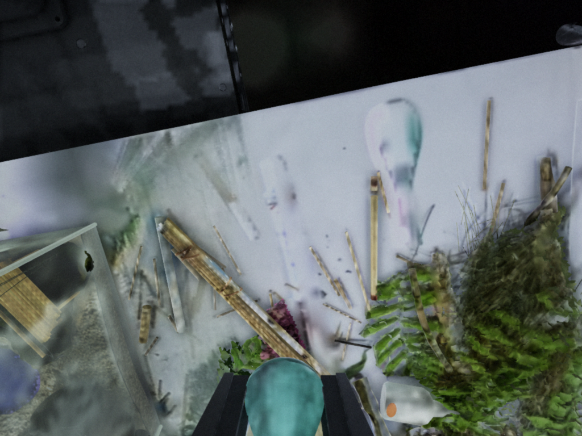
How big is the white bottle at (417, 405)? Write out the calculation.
True size ≈ 7.7 cm
Opposite edges: (380, 399), (459, 413)
Size in pixels = √((459 - 380)² + (413 - 399)²) = 80 px
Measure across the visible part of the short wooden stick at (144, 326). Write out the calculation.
True size ≈ 4.1 cm
Opposite edges: (143, 343), (147, 304)
Size in pixels = √((147 - 143)² + (343 - 304)²) = 39 px
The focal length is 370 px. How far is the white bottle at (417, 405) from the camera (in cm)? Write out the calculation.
Distance from the camera = focal length × true size / size in pixels = 370 × 7.7 / 80 = 35.6 cm
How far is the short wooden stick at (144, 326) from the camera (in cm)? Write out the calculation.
Distance from the camera = focal length × true size / size in pixels = 370 × 4.1 / 39 = 38.9 cm
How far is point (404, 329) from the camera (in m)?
0.374
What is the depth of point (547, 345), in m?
0.343
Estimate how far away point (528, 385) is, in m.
0.361
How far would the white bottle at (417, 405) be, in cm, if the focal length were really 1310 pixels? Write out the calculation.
Distance from the camera = focal length × true size / size in pixels = 1310 × 7.7 / 80 = 126.1 cm
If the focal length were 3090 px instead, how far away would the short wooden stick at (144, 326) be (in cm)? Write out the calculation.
Distance from the camera = focal length × true size / size in pixels = 3090 × 4.1 / 39 = 324.8 cm
